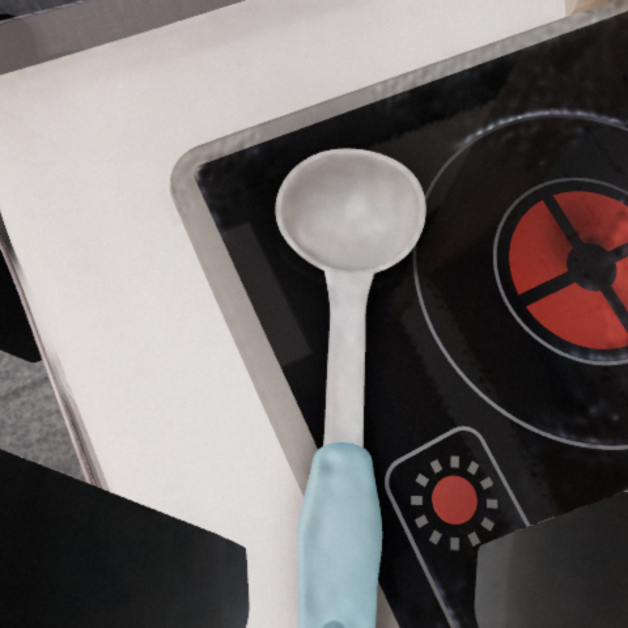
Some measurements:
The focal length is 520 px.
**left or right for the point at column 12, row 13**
left

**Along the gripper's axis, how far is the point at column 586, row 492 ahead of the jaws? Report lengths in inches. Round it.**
about 2 in

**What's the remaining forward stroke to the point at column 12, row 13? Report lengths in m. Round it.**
about 0.18 m

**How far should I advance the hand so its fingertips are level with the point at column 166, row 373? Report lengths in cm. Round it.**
about 6 cm

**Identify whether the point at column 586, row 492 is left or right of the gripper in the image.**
right

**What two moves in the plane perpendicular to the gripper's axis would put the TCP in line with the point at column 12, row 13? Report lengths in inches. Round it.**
left 6 in and up 5 in

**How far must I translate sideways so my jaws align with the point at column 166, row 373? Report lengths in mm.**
left 51 mm

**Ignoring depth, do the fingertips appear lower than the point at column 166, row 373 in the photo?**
yes

